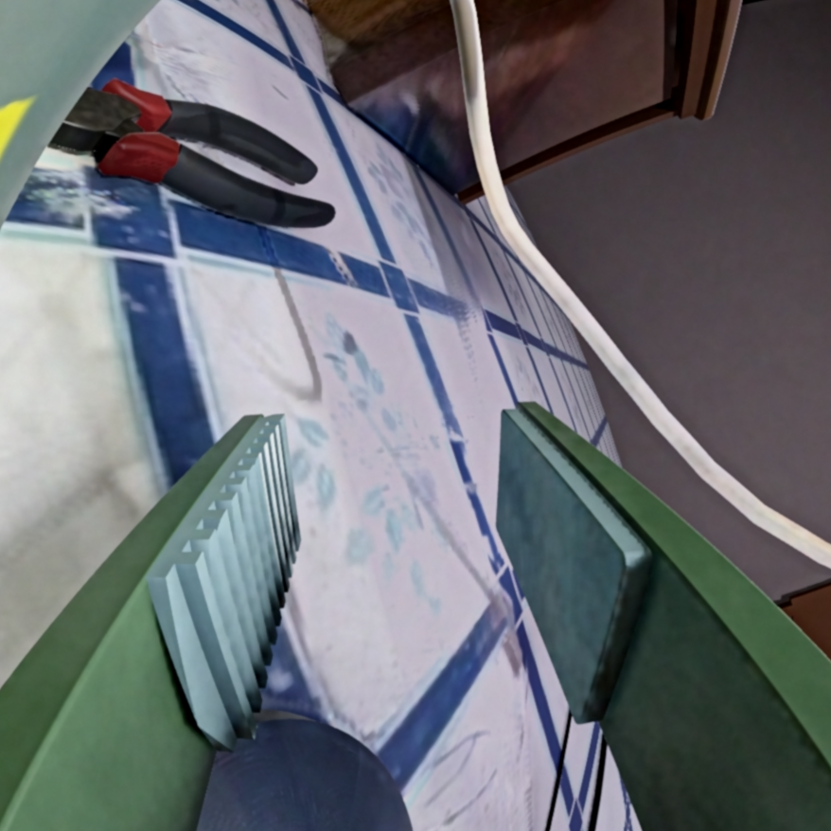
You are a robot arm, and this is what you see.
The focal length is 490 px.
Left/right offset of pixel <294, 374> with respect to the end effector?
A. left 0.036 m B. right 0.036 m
A

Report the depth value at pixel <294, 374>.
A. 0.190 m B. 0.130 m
A

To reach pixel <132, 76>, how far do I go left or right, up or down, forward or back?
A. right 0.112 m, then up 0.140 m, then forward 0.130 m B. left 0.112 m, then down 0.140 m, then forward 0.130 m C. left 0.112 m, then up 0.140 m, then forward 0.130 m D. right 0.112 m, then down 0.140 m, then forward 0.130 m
C

